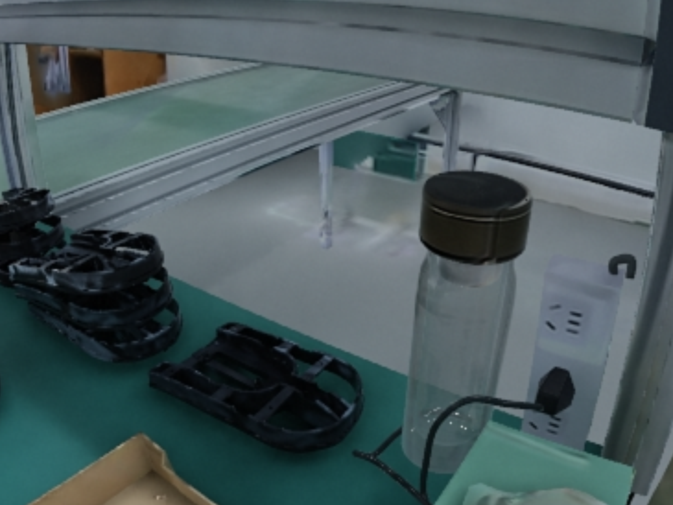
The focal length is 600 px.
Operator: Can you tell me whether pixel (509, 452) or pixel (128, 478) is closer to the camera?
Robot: pixel (509, 452)
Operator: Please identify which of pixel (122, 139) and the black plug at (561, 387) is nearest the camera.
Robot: the black plug at (561, 387)
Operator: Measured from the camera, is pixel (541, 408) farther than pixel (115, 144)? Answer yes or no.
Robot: no
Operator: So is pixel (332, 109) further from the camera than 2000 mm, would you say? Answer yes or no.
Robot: no
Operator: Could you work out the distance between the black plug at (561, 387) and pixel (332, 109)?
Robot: approx. 1101 mm
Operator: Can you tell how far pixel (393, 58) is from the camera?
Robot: approx. 181 mm
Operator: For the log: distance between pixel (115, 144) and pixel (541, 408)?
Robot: approx. 987 mm
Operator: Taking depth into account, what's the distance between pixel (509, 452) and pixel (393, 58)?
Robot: approx. 209 mm
